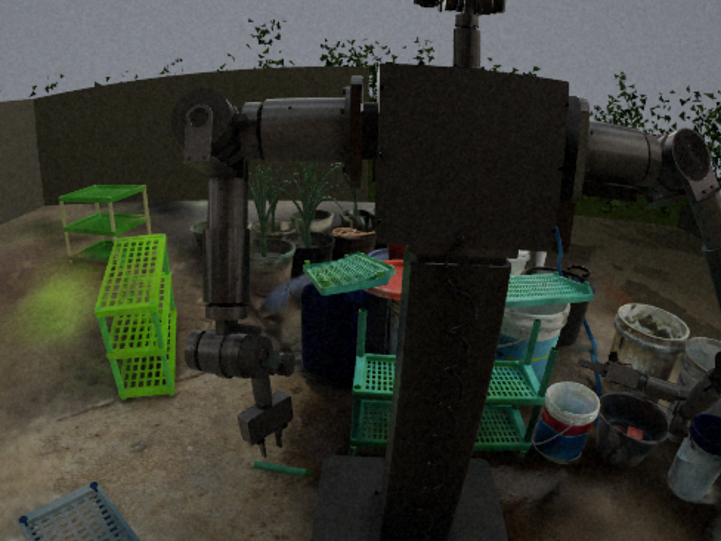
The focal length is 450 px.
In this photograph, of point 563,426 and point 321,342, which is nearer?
point 563,426

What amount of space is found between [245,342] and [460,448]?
443 millimetres

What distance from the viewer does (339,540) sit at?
0.932m

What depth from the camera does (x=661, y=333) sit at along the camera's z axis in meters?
1.520

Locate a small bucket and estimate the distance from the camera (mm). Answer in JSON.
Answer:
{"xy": [557, 435], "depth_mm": 1209}

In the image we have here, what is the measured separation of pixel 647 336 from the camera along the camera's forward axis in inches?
52.10

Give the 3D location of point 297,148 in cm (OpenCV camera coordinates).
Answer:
(-9.1, -18.0, 64.3)

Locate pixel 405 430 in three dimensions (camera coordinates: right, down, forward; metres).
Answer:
(0.085, 0.288, 0.777)

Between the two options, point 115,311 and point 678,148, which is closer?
point 678,148

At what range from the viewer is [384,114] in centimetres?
58.5

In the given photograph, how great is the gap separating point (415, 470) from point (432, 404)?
0.549 feet

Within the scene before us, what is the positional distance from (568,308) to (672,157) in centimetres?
93.0

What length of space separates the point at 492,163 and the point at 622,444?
1.039 meters

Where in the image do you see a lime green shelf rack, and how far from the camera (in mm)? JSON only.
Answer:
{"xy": [118, 309], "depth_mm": 1238}

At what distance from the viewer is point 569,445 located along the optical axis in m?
1.213

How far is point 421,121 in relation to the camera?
0.587 m

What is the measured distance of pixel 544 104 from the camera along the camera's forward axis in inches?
22.48

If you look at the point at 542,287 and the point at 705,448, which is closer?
the point at 705,448

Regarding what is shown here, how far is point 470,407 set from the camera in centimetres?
75.6

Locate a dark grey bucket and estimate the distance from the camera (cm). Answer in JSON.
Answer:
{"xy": [652, 417], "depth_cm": 123.6}
